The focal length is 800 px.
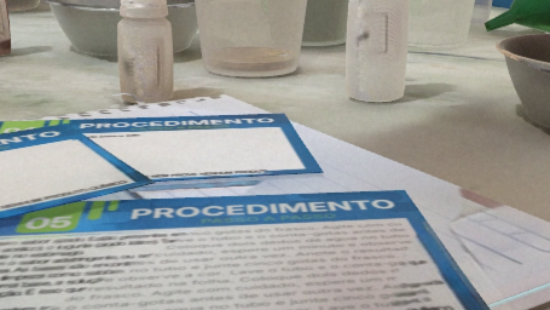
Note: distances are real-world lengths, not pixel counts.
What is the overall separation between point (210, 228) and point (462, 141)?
0.409 feet

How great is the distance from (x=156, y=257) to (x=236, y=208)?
3.4 cm

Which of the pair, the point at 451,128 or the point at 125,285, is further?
the point at 451,128

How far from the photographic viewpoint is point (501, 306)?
6.47 inches

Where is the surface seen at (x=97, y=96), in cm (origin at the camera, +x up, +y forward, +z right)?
(2.5, 35.0, -7.5)

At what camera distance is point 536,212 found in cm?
22.0

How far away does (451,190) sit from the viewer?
231 millimetres

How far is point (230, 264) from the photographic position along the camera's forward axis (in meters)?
0.178

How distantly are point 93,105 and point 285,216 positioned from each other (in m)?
0.153

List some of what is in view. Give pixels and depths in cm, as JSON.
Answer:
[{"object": "tall white dropper bottle", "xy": [374, 36], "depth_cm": 33.1}, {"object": "instruction card", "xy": [27, 172], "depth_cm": 23.0}]

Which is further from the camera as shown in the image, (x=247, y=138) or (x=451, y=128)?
(x=451, y=128)

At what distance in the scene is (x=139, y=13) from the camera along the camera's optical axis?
0.323 meters

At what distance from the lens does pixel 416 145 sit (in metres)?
0.282

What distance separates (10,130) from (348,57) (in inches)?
5.46

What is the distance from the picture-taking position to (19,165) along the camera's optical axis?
9.32 inches

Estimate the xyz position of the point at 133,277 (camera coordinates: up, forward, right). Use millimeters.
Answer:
(-26, 172, -30)

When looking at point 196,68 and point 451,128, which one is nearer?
point 451,128

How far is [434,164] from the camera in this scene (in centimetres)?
26.2
